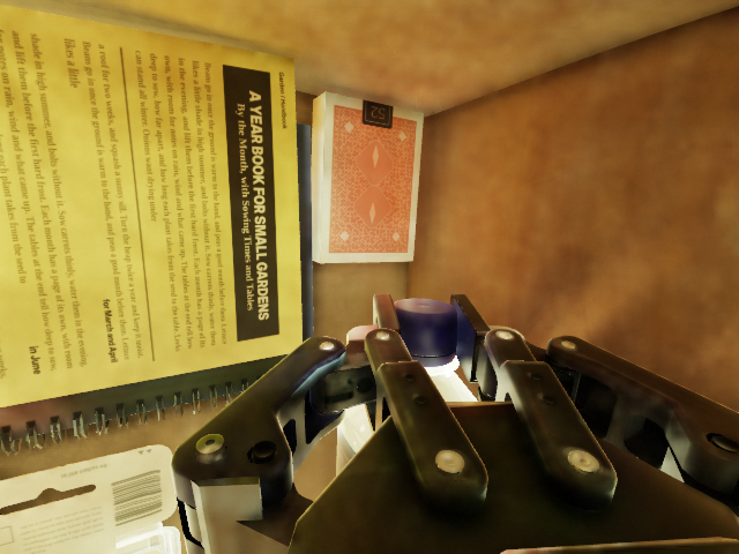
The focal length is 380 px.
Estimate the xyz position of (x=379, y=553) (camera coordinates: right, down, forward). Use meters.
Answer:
(0.002, 0.044, 0.061)

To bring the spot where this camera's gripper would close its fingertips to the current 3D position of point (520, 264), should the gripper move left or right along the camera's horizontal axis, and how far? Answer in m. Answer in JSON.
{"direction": "right", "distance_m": 0.050}

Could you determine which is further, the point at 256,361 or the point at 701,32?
the point at 256,361

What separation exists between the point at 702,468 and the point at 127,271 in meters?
0.188

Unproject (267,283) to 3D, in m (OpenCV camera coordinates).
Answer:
(-0.048, 0.003, 0.181)

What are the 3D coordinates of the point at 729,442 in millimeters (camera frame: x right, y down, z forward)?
(77, 35, 82)

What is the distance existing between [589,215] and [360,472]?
0.133m

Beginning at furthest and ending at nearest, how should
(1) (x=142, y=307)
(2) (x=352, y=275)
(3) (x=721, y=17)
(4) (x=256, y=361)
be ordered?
(2) (x=352, y=275) > (4) (x=256, y=361) > (1) (x=142, y=307) > (3) (x=721, y=17)

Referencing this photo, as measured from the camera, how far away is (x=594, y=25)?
12.8cm

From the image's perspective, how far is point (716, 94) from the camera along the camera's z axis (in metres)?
0.116

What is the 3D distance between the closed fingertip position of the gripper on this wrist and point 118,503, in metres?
0.173

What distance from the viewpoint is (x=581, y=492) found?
0.067 m

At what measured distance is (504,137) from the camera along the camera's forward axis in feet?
0.625

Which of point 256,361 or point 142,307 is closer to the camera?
point 142,307

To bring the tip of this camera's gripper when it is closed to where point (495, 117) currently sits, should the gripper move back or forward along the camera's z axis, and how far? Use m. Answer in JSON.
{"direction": "forward", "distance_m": 0.023}

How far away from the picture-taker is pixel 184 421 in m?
0.215

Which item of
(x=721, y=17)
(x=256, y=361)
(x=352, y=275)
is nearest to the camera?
(x=721, y=17)

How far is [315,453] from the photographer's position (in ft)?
0.854

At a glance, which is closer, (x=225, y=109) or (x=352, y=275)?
(x=225, y=109)

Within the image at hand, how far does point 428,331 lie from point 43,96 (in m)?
0.161

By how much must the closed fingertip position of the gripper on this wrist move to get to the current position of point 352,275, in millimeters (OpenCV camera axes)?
(-33, -17, 78)

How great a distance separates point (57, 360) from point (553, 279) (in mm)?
205

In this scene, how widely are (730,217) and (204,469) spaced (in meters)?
0.155

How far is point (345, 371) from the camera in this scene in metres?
0.116

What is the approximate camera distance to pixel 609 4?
0.115 m

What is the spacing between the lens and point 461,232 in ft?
0.724

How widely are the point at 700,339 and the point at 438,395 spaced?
0.096 m
